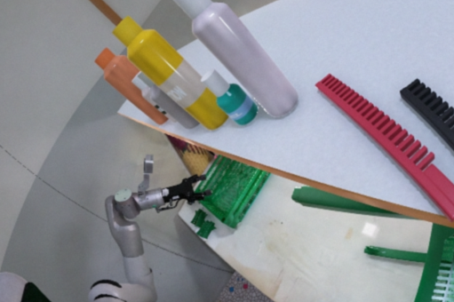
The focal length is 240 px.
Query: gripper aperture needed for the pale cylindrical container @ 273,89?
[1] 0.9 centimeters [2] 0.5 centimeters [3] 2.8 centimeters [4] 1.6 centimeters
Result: [3] 2.8 centimeters
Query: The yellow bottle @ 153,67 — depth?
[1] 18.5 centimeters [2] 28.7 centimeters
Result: [1] 18.5 centimeters
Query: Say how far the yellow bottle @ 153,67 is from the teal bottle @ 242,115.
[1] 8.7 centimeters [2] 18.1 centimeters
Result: [1] 8.7 centimeters
